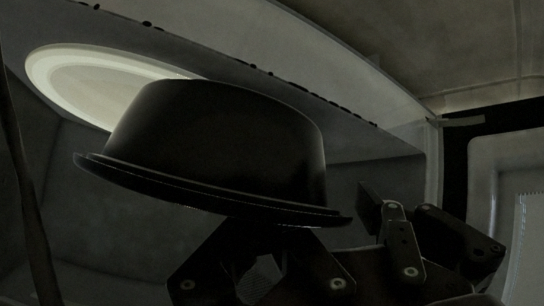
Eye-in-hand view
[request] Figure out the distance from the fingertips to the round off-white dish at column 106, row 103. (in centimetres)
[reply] The distance separating the round off-white dish at column 106, row 103 from the fingertips is 19.7cm.
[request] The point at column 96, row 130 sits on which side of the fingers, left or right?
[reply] With respect to the fingers, the point at column 96, row 130 is located on the left.
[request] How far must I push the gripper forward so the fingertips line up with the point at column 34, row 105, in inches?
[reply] Moving straight along its axis, the tool tip reaches the level of the point at column 34, row 105 after 1.4in.
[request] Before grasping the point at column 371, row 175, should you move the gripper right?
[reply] Yes
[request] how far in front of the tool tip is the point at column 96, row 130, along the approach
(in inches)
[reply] The gripper's remaining advance to be level with the point at column 96, row 130 is 6.1in.
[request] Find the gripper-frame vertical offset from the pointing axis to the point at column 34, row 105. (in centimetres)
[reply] The up/down move of the end effector in its own frame that lines it up with the point at column 34, row 105 is 7.1cm up.
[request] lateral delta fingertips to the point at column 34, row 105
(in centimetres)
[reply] Measured left/right from the fingertips, the point at column 34, row 105 sits 33.1cm to the left.
